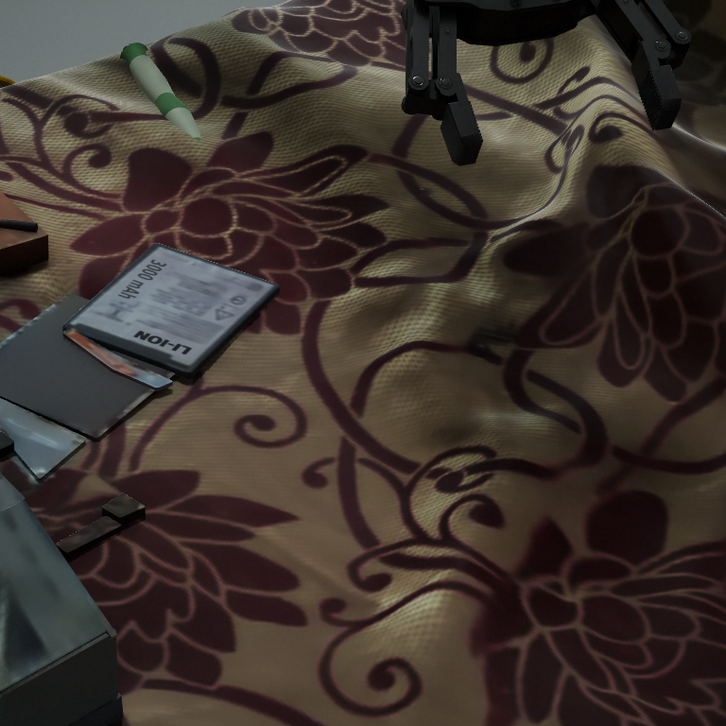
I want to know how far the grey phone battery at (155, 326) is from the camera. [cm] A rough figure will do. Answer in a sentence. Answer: The depth of the grey phone battery at (155, 326) is 114 centimeters.
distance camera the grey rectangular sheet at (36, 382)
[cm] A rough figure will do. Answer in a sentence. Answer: The grey rectangular sheet at (36, 382) is at a depth of 111 centimeters.
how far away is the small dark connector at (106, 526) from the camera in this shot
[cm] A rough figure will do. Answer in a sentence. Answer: Looking through the camera, the small dark connector at (106, 526) is about 103 centimeters away.
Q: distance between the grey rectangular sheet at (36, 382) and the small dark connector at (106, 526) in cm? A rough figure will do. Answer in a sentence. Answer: The small dark connector at (106, 526) lies at a distance from the grey rectangular sheet at (36, 382) of about 10 centimeters.
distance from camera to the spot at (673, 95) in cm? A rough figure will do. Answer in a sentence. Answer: The spot at (673, 95) has a depth from the camera of 104 centimeters.
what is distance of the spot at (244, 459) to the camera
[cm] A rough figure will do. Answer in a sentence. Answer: The camera sees the spot at (244, 459) at a depth of 108 centimeters.
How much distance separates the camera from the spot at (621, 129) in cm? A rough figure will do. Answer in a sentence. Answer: Looking through the camera, the spot at (621, 129) is about 123 centimeters away.
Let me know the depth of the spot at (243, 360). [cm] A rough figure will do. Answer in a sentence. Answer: The image puts the spot at (243, 360) at a depth of 113 centimeters.
